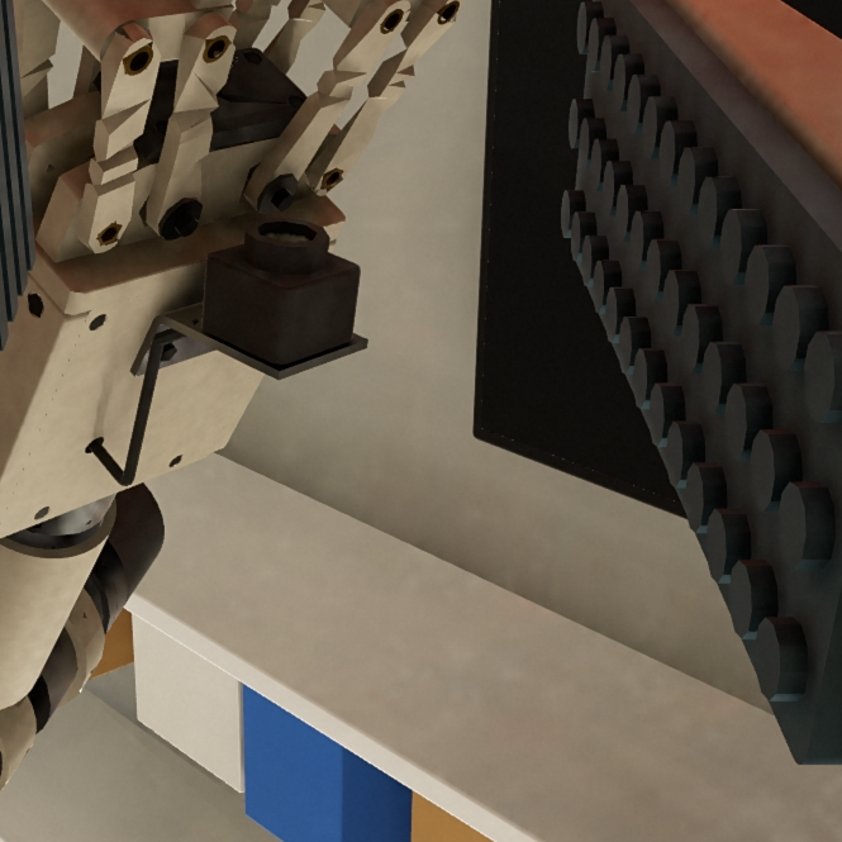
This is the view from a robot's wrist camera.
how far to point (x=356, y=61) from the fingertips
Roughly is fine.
22cm
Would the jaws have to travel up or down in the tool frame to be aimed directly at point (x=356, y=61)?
down
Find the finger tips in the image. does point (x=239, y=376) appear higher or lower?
lower
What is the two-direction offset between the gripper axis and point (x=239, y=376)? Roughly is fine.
left by 1cm and down by 14cm
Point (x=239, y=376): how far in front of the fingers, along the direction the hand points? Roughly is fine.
24cm
